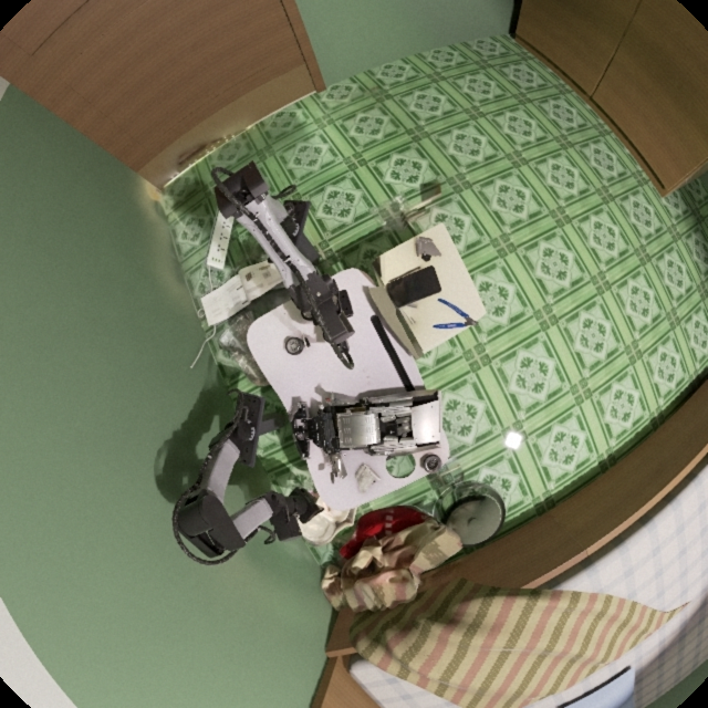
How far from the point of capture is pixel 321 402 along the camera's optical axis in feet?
2.892

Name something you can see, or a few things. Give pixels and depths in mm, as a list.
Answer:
- cream cardboard box (395, 260): 901 mm
- open instruction booklet (222, 300): 1223 mm
- black phone (418, 283): 879 mm
- white power strip (225, 228): 1230 mm
- round container (475, 523): 939 mm

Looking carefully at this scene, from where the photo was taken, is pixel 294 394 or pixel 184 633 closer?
pixel 184 633

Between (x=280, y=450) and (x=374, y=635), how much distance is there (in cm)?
73.1

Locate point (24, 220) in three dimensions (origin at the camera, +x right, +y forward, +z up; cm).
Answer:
(-84.2, 49.2, 34.1)

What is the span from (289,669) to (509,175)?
184.1 cm

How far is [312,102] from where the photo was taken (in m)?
1.259

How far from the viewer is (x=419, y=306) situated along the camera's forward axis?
882 mm

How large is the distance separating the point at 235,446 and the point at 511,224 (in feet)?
3.871

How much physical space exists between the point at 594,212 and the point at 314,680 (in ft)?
6.381

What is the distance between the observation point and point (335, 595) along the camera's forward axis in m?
1.001

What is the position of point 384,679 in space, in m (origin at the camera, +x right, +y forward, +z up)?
(0.096, 0.676, -1.026)

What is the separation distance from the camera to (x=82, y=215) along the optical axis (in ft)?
2.413

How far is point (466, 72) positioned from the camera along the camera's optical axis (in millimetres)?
1148

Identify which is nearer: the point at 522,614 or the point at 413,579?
the point at 522,614

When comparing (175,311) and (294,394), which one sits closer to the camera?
(294,394)

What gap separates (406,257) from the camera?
2.943 ft

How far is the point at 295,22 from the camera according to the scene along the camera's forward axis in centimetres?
82.2
